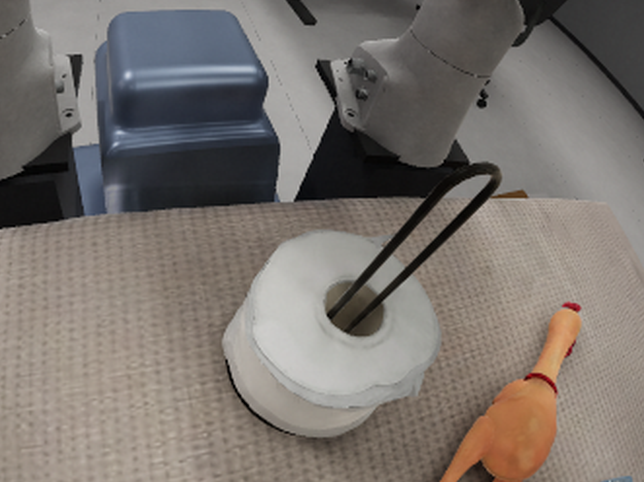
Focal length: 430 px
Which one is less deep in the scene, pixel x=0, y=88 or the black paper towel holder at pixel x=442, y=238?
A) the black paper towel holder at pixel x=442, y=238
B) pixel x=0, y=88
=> A
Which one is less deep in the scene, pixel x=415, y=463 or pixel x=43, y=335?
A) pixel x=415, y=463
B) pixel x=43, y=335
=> B
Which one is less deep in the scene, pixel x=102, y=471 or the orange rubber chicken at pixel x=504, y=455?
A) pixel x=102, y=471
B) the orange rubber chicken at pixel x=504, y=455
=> A
